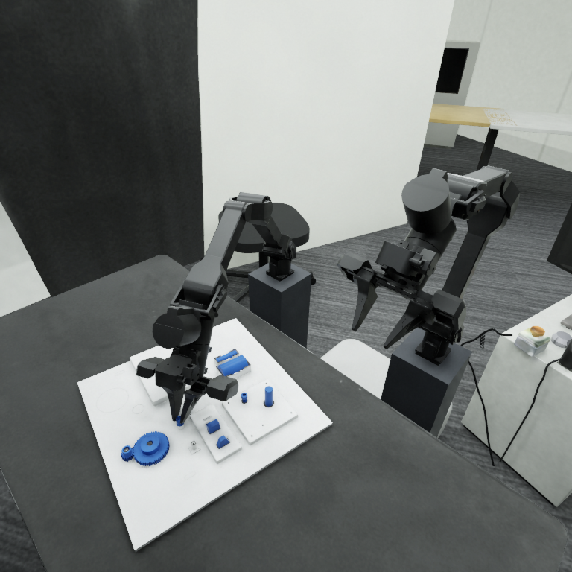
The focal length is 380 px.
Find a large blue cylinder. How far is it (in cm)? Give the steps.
Position in the image: (227, 370)
Endpoints: (221, 371), (246, 360)
Size in the image = √((246 − 221)² + (371 − 360)²) = 27 px
Real size ≈ 6.0 cm
Depth = focal length × real size / size in the image = 380 × 6.0 / 27 = 84.4 cm
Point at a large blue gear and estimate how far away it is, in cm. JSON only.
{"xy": [145, 453], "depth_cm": 67.4}
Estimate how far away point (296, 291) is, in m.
1.18
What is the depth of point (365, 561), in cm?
56.5
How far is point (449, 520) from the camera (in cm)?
61.4
